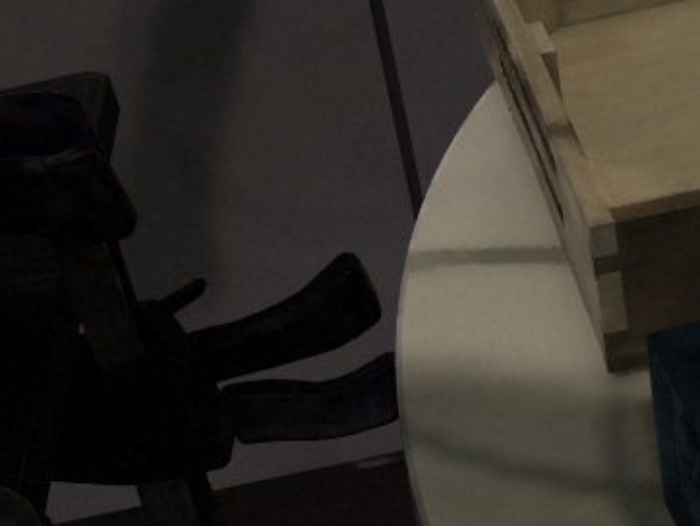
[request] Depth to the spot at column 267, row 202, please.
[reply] 1.44 metres.
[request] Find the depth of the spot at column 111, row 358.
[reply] 0.48 metres.
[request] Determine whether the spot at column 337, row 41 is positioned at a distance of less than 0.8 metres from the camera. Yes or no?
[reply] No.
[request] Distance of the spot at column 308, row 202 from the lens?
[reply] 1.45 metres.
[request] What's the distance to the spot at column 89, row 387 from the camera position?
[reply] 0.49 metres.
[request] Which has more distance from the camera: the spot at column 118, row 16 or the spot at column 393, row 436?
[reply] The spot at column 393, row 436.
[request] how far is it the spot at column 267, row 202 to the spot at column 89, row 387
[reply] 0.96 metres.
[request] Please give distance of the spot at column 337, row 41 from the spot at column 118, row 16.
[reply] 0.21 metres.
